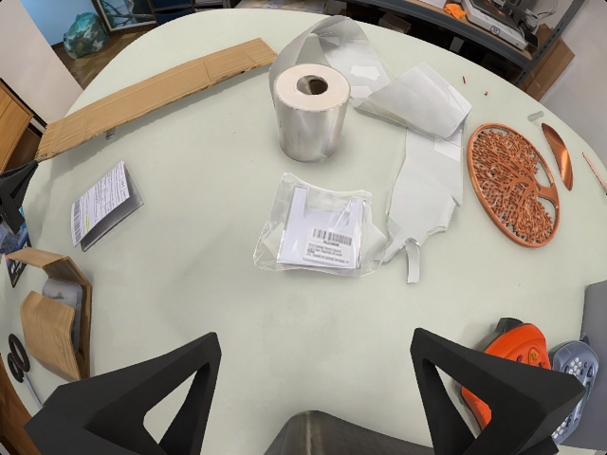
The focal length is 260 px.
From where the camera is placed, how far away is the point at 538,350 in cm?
17.2

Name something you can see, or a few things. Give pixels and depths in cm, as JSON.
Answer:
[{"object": "copper tree ornament", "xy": [506, 155], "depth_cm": 30.4}, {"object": "brown cardboard", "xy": [242, 57], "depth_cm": 33.4}, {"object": "folded printed paper", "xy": [111, 198], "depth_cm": 24.9}, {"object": "white label roll", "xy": [321, 91], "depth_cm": 23.9}, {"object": "white label backing strip", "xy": [435, 173], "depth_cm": 28.9}]

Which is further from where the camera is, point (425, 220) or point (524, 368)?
point (425, 220)

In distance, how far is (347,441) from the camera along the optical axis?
154 mm

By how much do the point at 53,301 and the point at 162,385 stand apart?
296 mm

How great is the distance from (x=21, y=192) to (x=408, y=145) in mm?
537

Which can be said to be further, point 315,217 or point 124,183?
point 124,183

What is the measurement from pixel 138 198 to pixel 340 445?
32.7cm

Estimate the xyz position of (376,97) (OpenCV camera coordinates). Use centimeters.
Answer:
(8.8, -15.8, 28.1)

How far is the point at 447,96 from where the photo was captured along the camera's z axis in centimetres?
26.3

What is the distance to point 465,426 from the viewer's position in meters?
0.066

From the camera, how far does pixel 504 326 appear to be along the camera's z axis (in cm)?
20.2

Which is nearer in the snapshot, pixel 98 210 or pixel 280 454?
pixel 280 454

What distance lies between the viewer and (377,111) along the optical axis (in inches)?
11.80

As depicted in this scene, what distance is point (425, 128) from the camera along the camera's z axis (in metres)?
0.297

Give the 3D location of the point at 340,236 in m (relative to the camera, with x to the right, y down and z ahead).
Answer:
(0.033, 0.008, 0.224)

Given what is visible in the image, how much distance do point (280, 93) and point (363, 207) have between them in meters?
0.129

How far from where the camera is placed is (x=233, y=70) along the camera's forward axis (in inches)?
12.48
